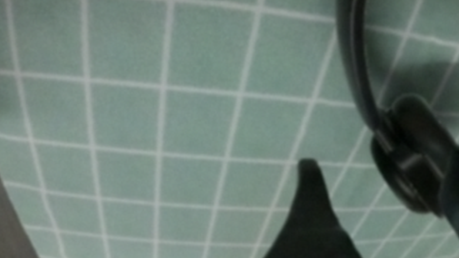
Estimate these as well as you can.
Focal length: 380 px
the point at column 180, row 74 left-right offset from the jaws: Left: 3 inches.
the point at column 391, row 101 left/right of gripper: Right.
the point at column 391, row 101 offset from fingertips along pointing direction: 4 inches.
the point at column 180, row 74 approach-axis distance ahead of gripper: 3 inches.
